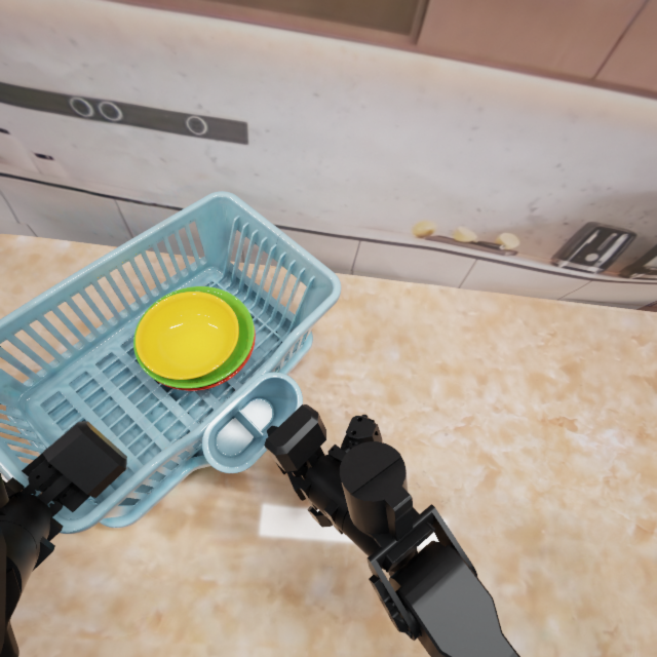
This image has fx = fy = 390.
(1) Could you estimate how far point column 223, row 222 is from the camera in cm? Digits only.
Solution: 66.3
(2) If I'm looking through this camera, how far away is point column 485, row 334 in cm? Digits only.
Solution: 80.7
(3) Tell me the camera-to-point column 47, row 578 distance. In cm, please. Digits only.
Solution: 52.4
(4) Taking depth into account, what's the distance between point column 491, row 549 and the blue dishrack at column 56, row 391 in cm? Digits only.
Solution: 70.5
